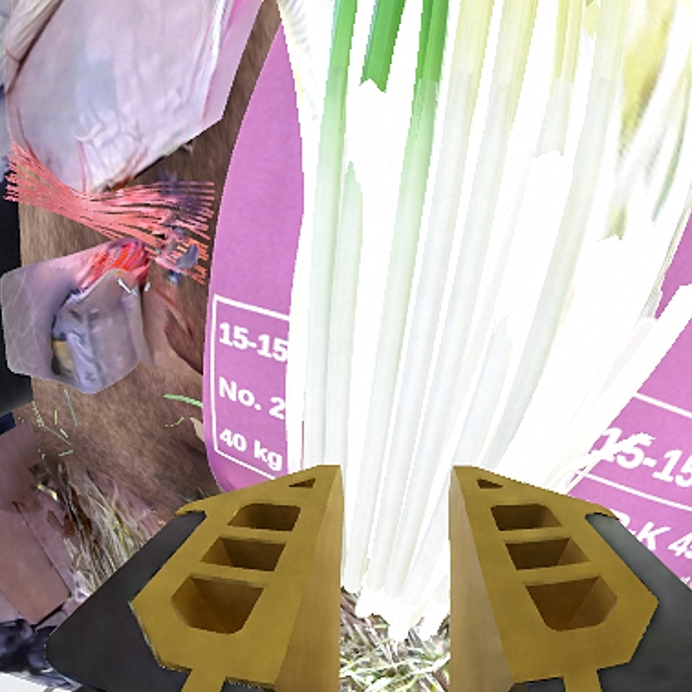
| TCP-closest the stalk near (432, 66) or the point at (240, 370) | The stalk near (432, 66) |
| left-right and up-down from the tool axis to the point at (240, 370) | Left: 9.7 cm, down: 6.0 cm |
